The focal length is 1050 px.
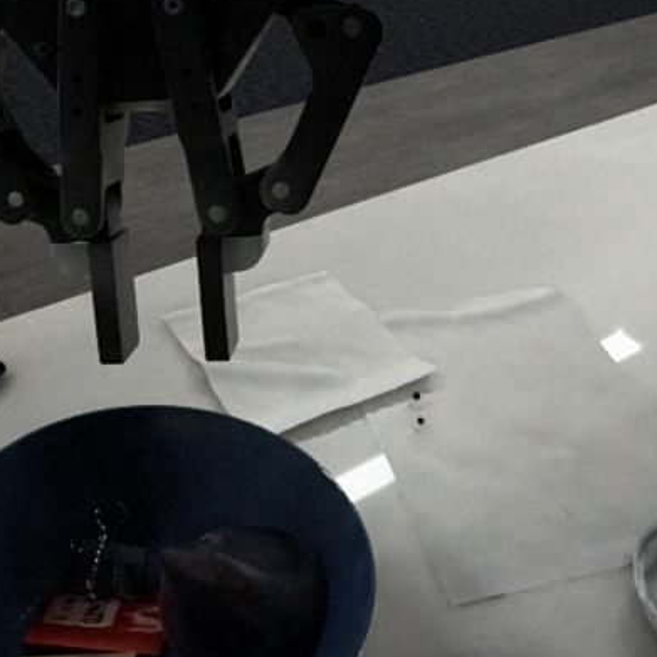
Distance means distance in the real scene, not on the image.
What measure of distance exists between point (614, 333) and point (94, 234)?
0.457 m

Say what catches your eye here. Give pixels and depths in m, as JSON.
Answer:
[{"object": "dark pouch", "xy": [249, 617], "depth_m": 0.419}, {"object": "red sachet", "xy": [121, 629], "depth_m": 0.452}, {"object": "white paper napkin", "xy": [551, 437], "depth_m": 0.593}]

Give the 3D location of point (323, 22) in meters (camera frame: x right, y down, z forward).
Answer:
(-0.001, -0.081, 0.275)

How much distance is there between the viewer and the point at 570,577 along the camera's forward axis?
0.517 m

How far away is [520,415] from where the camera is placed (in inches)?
23.74

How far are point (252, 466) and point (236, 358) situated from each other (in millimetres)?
137

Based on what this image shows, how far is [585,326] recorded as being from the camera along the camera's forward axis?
67.5 centimetres

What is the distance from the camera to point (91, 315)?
63.4 cm

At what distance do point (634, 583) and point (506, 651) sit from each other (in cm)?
8.2

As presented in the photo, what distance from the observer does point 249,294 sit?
2.169ft

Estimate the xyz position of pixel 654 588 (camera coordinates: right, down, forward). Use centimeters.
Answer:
(15.8, 12.6, 51.7)

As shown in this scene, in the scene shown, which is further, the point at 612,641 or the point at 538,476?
the point at 538,476

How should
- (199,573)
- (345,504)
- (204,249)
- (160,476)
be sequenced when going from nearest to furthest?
(204,249) < (199,573) < (345,504) < (160,476)

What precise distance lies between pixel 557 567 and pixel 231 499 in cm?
16.4

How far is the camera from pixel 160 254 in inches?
85.13

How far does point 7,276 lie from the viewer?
2046 mm

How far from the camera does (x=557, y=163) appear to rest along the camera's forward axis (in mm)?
856

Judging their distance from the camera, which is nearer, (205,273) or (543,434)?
(205,273)
